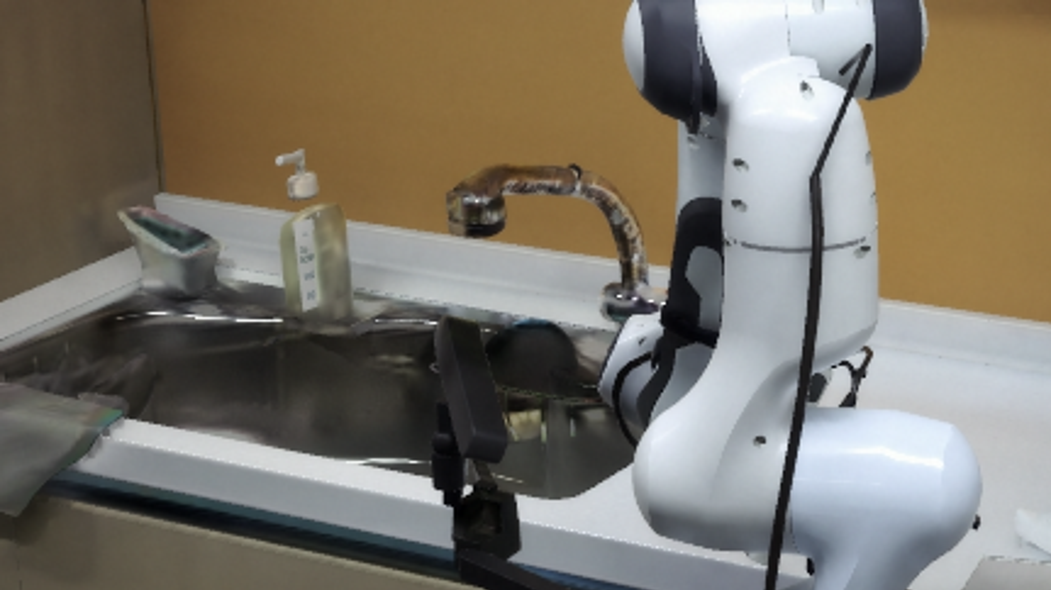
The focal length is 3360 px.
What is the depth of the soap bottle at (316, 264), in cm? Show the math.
Actual span: about 13.3 cm
Edges: (309, 207), (323, 321)
Span in the image = sqrt((323 - 309)^2 + (321 - 207)^2) = 115 px
Distance from the camera = focal length * actual span / span in the image = 3360 * 13.3 / 115 = 388.6 cm
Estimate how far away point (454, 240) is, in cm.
392.9
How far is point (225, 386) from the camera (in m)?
3.924
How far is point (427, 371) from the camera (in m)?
3.878
